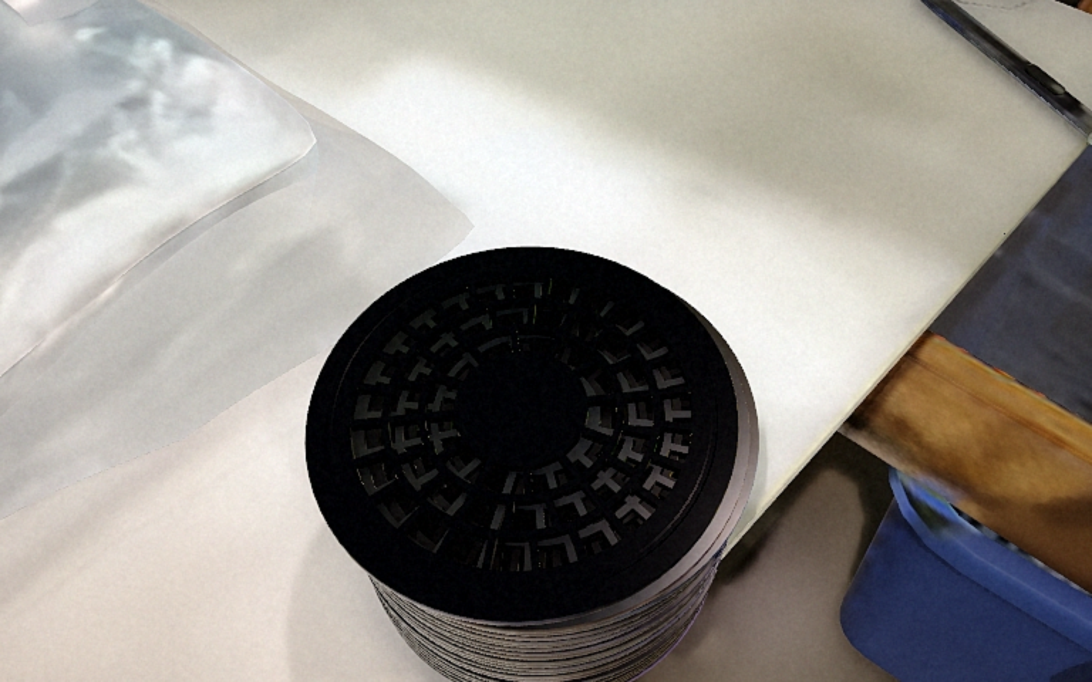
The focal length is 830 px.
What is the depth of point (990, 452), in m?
0.360
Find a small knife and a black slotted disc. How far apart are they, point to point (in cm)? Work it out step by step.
Small knife: pixel (1040, 88), depth ≈ 34.1 cm
Black slotted disc: pixel (532, 399), depth ≈ 19.5 cm
Gap across the image ≈ 23.6 cm
Depth gap = 34.1 − 19.5 = 14.6 cm
Total distance = √(gap across the image² + depth gap²) = √(23.6² + 14.6²) = 27.8 cm
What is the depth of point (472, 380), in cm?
19.9
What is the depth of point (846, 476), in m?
0.684
